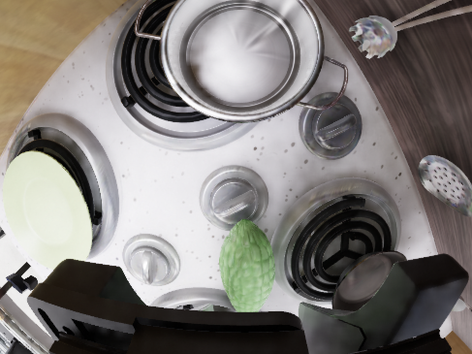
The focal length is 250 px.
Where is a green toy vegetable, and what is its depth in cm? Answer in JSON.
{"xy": [243, 276], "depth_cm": 15.5}
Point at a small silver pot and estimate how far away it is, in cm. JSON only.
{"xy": [242, 55], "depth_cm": 13.6}
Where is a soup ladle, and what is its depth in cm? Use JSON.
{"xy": [462, 304], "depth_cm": 19.4}
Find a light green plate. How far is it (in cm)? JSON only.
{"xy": [53, 210], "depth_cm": 13.8}
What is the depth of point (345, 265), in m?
0.210
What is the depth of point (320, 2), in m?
0.144
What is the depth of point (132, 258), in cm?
16.9
